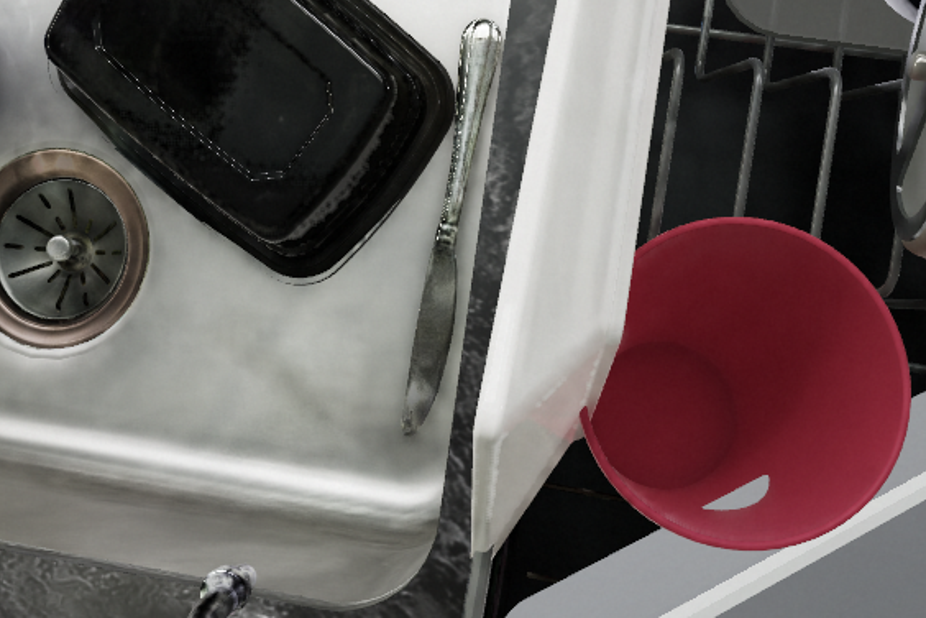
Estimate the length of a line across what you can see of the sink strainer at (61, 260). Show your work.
Actual span ~ 8.3 cm
Edge pixels: (61, 179), (61, 320)
Apparent span = 320 - 179 = 141 px
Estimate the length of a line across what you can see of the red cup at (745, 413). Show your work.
Actual span ~ 7.7 cm
Edge pixels: (702, 543), (807, 233)
Apparent span = sqrt((807 - 702)**2 + (543 - 233)**2) = 327 px
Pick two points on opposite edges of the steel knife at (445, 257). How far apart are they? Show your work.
Actual span ~ 22.6 cm
Edge pixels: (416, 432), (485, 18)
Apparent span = sqrt((485 - 416)**2 + (432 - 18)**2) = 420 px
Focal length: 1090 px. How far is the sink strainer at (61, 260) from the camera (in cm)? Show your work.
Depth = focal length * actual span / apparent span = 1090 * 8.3 / 141 = 64.2 cm
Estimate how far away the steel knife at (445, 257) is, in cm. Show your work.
Depth = focal length * actual span / apparent span = 1090 * 22.6 / 420 = 58.7 cm
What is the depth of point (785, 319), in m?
0.301
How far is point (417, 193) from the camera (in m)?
0.595
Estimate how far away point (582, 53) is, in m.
0.206
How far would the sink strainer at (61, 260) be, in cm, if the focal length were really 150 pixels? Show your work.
Depth = focal length * actual span / apparent span = 150 * 8.3 / 141 = 8.8 cm
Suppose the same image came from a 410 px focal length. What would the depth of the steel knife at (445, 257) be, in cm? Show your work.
Depth = focal length * actual span / apparent span = 410 * 22.6 / 420 = 22.1 cm
